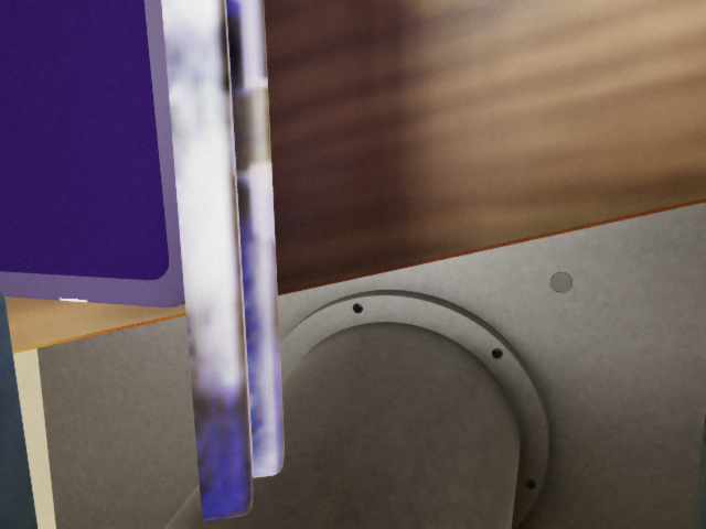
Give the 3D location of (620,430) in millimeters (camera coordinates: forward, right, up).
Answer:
(485, 163, -101)

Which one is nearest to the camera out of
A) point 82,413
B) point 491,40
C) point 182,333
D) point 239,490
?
point 239,490

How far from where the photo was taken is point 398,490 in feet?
1.07

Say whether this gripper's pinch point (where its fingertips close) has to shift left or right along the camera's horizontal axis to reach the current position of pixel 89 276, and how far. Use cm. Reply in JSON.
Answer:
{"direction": "left", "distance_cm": 4.8}

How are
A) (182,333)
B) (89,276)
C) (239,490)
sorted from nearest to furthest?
(239,490), (89,276), (182,333)

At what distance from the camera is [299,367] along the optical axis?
18.38 inches

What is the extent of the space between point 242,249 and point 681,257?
1.389 ft

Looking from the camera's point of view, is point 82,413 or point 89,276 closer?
point 89,276

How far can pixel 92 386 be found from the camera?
575 millimetres

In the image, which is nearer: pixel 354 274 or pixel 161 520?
pixel 354 274

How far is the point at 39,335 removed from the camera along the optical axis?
15.9cm

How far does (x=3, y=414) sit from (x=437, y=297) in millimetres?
433

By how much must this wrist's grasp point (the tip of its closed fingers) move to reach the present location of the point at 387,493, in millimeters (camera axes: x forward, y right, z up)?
(252, 14, -77)

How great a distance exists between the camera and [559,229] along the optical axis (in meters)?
0.13

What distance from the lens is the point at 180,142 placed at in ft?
0.21

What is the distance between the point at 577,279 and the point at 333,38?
0.37 meters

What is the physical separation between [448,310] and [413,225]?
350 mm

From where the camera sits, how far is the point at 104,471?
1.949ft

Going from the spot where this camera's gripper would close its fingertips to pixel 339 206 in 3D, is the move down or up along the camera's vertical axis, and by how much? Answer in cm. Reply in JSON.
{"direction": "up", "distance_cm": 2.5}

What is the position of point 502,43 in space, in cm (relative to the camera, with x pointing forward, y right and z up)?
(12.2, 2.3, 3.4)

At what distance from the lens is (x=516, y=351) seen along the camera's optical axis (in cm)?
48.7

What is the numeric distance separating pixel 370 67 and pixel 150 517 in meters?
0.54

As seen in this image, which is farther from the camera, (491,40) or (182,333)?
(182,333)

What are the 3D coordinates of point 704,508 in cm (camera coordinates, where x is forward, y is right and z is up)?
(6.7, 3.0, -2.1)

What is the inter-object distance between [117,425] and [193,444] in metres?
0.06

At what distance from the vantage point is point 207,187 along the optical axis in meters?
0.07

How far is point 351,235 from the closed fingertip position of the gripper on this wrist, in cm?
7.0
